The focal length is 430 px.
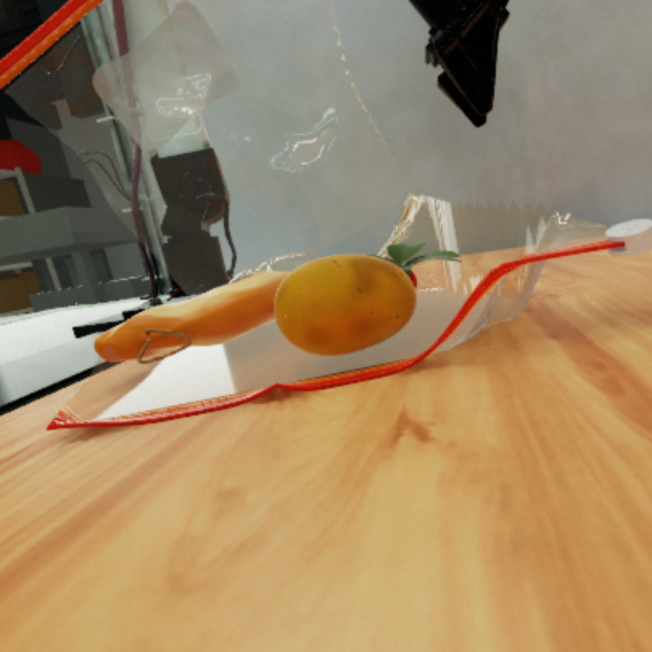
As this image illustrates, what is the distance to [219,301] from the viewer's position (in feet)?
0.826

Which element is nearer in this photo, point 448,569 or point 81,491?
point 448,569

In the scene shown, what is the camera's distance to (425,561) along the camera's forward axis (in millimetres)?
72

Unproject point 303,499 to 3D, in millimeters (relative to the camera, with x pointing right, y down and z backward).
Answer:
(-5, 41, -98)

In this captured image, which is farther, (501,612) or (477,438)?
(477,438)

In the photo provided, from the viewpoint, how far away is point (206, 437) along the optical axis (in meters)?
0.146

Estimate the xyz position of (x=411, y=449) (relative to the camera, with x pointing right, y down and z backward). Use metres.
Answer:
(0.023, 0.033, -0.111)

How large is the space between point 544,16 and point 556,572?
2.590 ft

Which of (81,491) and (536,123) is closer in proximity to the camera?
(81,491)

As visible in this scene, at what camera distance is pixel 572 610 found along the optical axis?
0.057 metres

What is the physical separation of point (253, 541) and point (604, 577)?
63mm

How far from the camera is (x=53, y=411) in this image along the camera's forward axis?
8.31 inches

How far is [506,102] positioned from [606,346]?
0.633 metres

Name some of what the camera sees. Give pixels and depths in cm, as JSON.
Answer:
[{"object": "yellow fake food", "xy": [382, 293], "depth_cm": 18.9}]

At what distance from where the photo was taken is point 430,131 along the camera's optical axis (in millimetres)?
698

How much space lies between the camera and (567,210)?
0.669 meters

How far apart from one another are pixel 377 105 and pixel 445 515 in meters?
0.741

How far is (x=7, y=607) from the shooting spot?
3.27 inches
